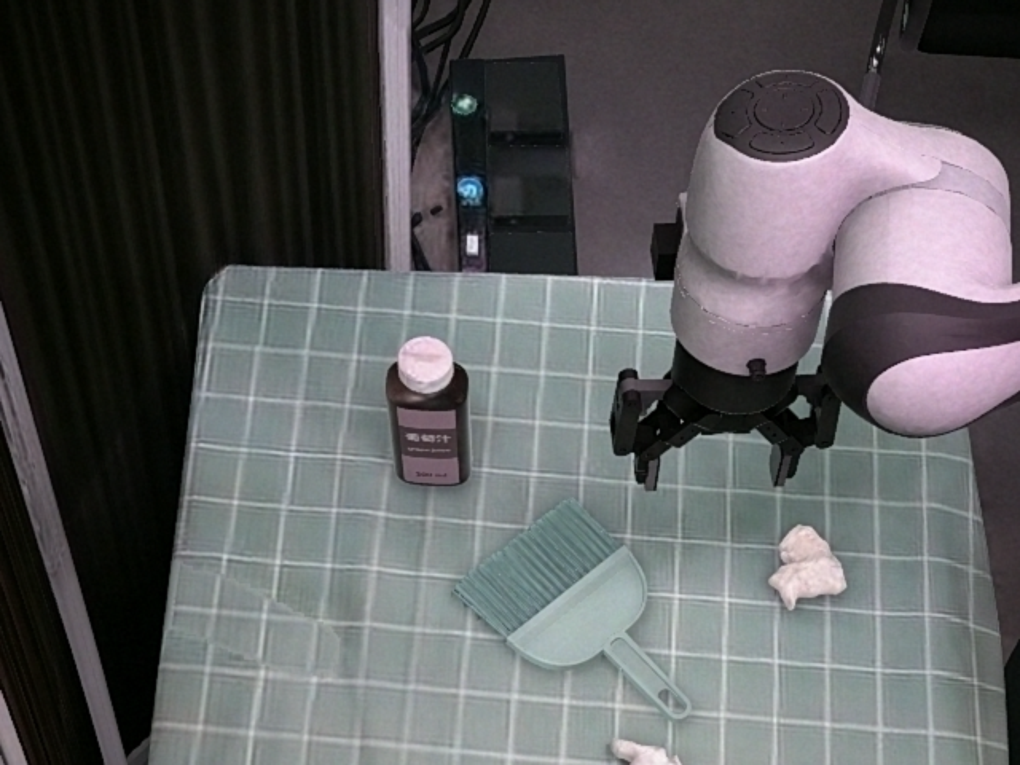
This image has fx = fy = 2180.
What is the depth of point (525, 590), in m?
1.655
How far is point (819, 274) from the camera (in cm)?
122.5
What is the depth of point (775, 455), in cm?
141.2
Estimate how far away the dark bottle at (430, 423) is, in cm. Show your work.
Physical span ≈ 6.1 cm
Edge pixels: (388, 423), (470, 423)
Span in the image = 470 − 388 = 82 px
Depth = focal length × physical span ÷ span in the image = 2180 × 6.1 ÷ 82 = 162.2 cm
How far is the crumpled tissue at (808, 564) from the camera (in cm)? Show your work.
Physical span ≈ 5.3 cm
Edge pixels: (775, 587), (830, 551)
Span in the image = √((830 − 775)² + (587 − 551)²) = 66 px
Depth = focal length × physical span ÷ span in the image = 2180 × 5.3 ÷ 66 = 175.1 cm
